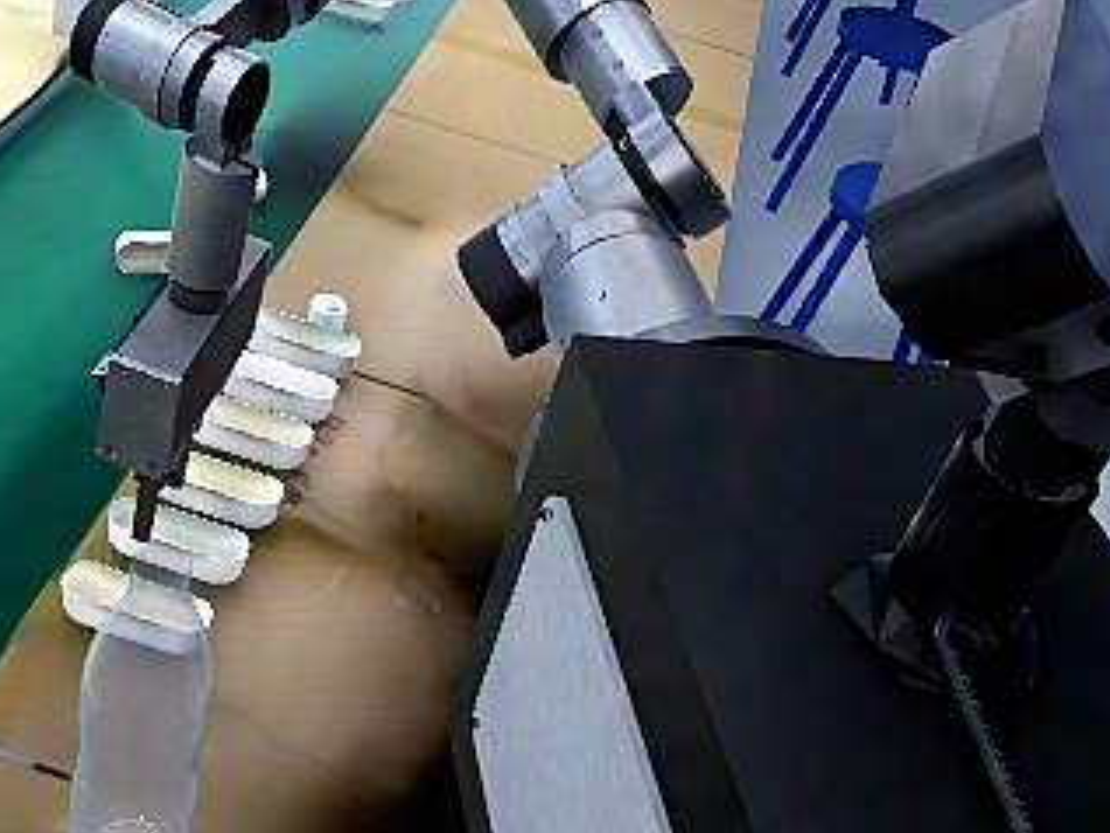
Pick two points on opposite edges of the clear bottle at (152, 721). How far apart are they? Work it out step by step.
Physical size ≈ 6.8 cm
Endpoints: (81, 715), (206, 726)
Apparent size = √((206 - 81)² + (726 - 715)²) = 125 px
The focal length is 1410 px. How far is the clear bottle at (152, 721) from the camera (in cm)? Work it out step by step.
Depth = focal length · physical size / apparent size = 1410 · 6.8 / 125 = 76.7 cm
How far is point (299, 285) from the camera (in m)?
1.431
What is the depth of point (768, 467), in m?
0.493
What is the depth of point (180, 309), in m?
0.834
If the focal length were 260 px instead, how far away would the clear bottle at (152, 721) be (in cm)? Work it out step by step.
Depth = focal length · physical size / apparent size = 260 · 6.8 / 125 = 14.1 cm
